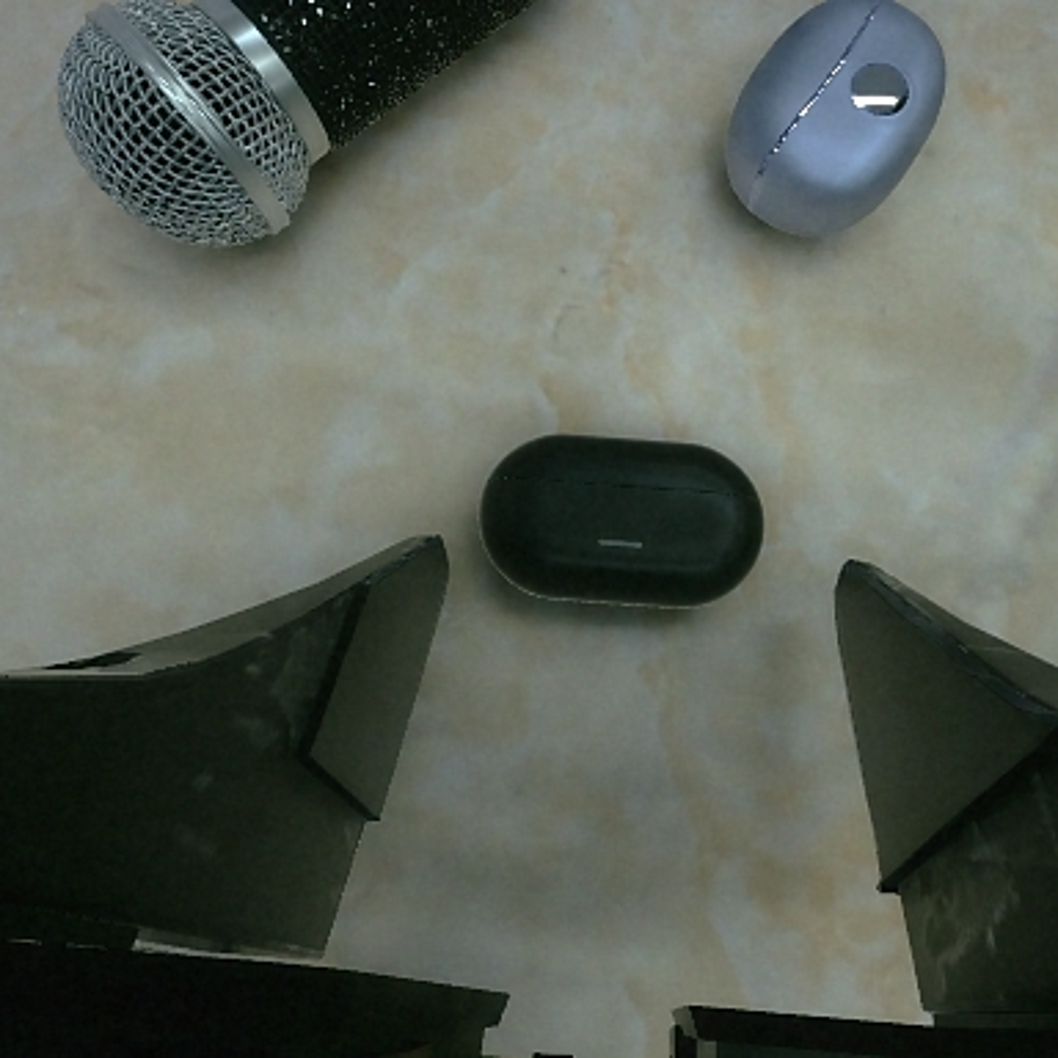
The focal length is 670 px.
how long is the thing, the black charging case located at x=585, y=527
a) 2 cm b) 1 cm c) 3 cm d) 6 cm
d) 6 cm
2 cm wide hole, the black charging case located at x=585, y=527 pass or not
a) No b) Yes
a) No
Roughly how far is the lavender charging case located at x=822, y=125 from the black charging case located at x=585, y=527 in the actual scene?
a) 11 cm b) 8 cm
a) 11 cm
